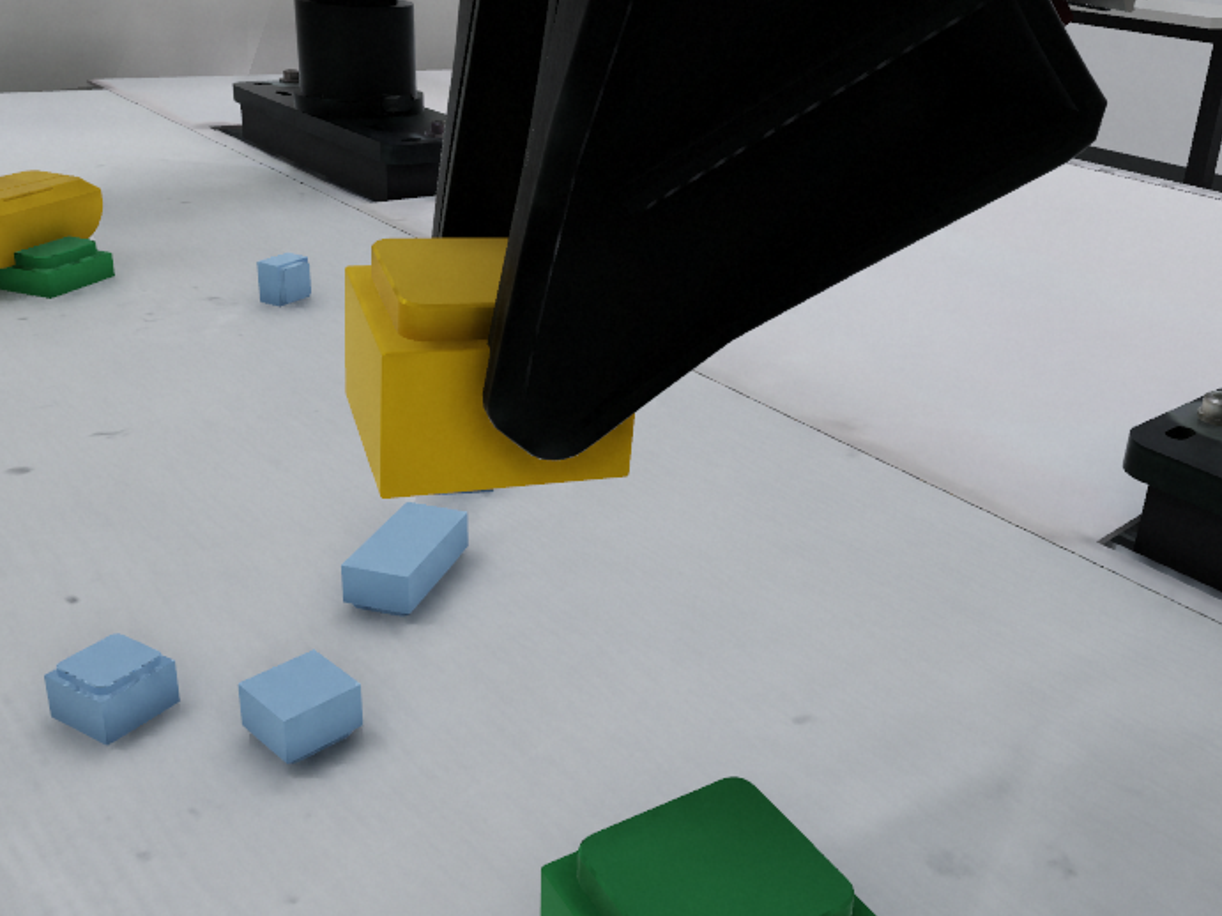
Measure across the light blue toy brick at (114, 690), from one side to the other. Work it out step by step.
Physical span ~ 1.9 cm
Edge pixels: (87, 647), (137, 728)
Apparent span = sqrt((137 - 87)**2 + (728 - 647)**2) = 95 px
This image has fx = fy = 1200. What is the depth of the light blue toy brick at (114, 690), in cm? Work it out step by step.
Distance from the camera = focal length * physical span / apparent span = 1200 * 1.9 / 95 = 24.0 cm
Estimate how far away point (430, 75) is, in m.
0.98
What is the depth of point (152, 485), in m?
0.31
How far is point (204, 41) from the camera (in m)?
0.88
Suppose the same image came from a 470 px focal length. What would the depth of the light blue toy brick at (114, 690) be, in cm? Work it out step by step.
Distance from the camera = focal length * physical span / apparent span = 470 * 1.9 / 95 = 9.4 cm
